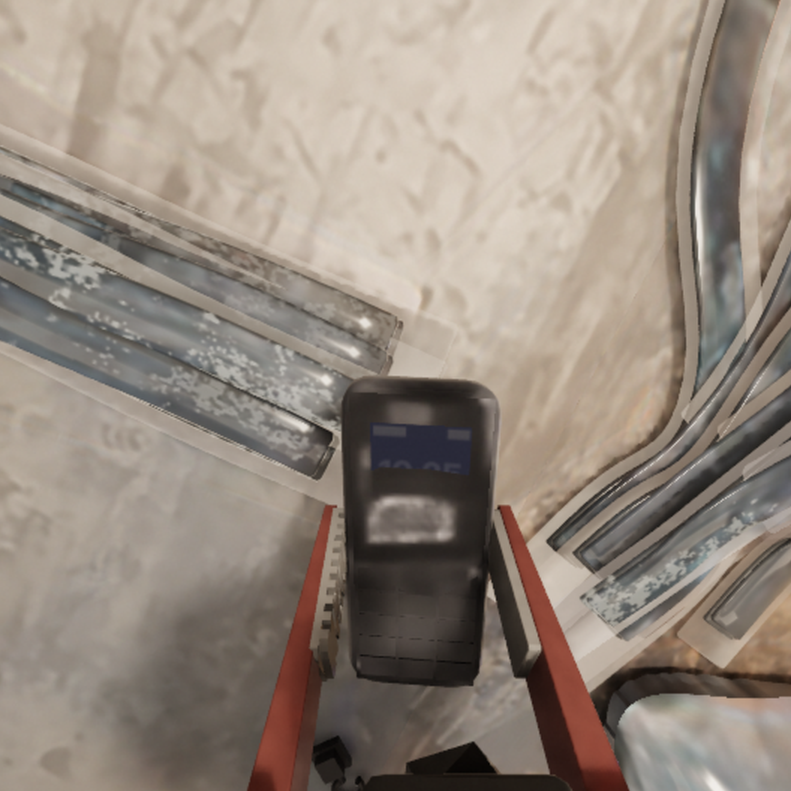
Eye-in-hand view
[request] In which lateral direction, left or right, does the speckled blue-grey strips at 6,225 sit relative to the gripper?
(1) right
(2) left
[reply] 2
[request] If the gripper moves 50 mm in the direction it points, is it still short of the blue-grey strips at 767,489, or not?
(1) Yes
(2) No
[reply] 2
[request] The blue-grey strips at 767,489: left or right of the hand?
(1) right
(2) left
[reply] 1
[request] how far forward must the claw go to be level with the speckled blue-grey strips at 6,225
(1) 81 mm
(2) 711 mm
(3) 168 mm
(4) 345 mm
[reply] 1
